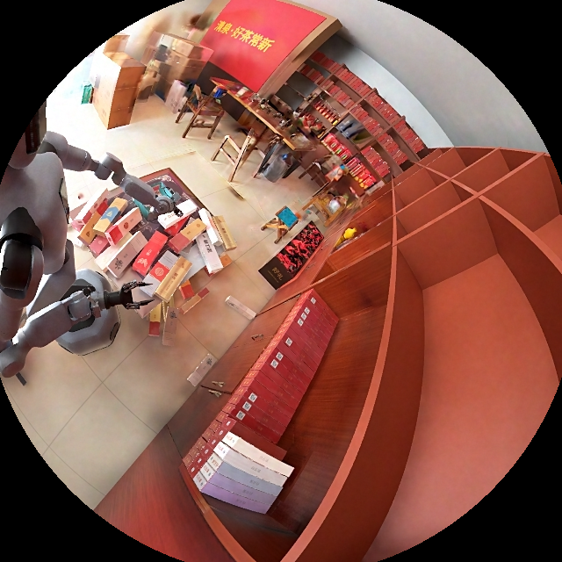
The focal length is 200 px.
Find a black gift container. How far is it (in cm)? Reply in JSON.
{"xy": [297, 256], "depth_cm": 203.7}
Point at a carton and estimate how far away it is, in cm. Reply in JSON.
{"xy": [170, 338], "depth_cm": 129.5}
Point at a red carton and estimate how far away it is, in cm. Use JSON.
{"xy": [247, 382], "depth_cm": 82.4}
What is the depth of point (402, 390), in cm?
43.1
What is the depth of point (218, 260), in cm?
128.5
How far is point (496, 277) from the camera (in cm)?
51.8
